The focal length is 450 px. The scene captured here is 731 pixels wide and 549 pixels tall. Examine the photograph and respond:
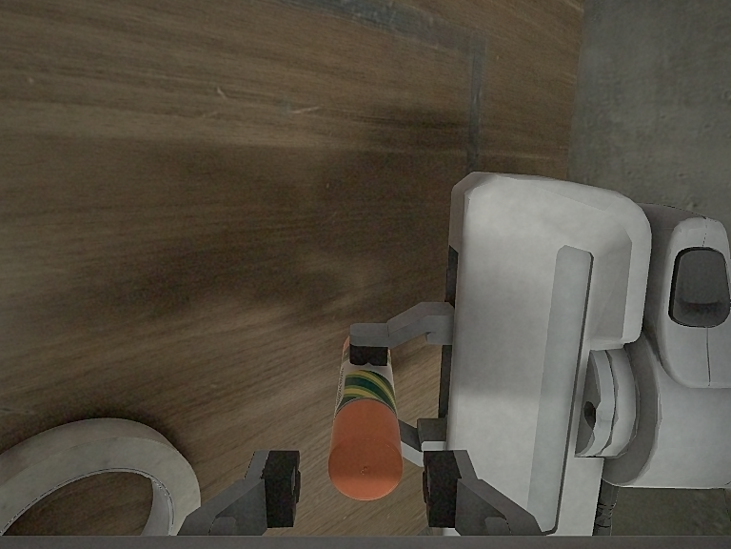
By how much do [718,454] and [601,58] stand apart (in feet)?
1.691

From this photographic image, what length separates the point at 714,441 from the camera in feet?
0.583

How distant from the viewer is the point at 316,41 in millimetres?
286

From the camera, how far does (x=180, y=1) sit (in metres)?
0.226

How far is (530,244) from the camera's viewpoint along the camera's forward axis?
0.186 metres

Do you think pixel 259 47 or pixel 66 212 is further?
pixel 259 47

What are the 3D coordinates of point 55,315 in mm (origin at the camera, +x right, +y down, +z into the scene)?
(-144, 19, 211)

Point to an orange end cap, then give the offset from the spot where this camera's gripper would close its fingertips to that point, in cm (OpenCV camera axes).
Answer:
[365,438], offset (0.2, -1.1, -0.4)

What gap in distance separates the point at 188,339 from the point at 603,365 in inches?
8.41

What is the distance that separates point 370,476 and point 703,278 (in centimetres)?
14.7

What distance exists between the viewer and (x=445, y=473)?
141 mm

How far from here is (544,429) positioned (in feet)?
0.684

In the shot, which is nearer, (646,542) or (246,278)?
(646,542)

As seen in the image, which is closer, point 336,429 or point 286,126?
point 336,429

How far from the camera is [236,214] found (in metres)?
0.268

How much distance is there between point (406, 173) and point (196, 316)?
0.654 feet

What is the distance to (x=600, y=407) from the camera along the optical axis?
0.190 metres

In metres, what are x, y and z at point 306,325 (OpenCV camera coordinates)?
(-0.041, 0.036, 0.321)
